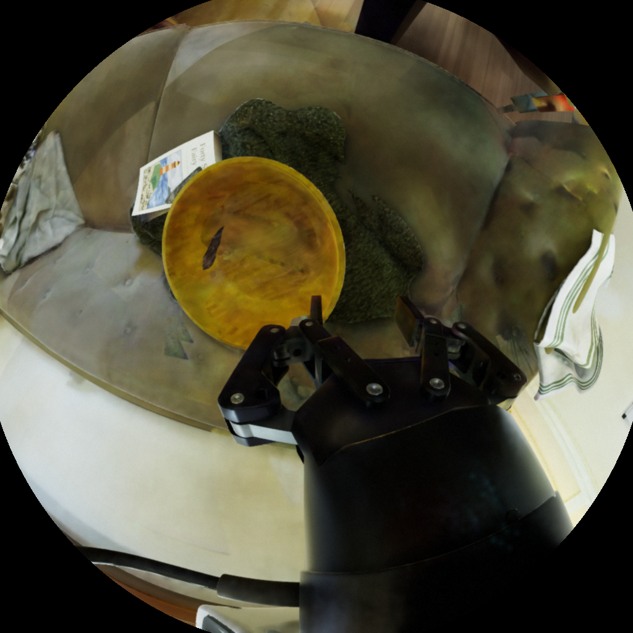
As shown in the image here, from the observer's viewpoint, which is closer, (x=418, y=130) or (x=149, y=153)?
(x=418, y=130)

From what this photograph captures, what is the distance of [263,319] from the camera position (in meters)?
0.39

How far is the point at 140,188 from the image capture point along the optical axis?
0.31 meters

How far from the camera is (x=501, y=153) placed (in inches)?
12.09

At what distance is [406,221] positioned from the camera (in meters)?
0.41

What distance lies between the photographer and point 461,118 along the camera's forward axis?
0.28 meters

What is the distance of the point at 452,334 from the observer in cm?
12.1

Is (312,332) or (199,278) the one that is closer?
(312,332)

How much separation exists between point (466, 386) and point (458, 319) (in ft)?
1.54

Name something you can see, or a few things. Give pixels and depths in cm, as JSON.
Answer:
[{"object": "striped towel", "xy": [569, 340], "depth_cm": 21.4}, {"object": "book", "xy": [175, 167], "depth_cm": 30.0}, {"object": "yellow bowl", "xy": [237, 292], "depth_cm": 41.0}]

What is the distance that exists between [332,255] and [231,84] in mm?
405

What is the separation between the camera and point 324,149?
0.33 m

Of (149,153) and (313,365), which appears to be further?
(149,153)

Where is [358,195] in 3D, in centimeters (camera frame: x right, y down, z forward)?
(7.9, -23.1, 39.0)

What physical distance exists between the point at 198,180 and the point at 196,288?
0.19m

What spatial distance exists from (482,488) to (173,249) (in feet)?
1.33

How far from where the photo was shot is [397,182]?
1.218ft

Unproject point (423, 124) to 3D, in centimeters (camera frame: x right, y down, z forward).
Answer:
(20.6, -36.9, 29.8)
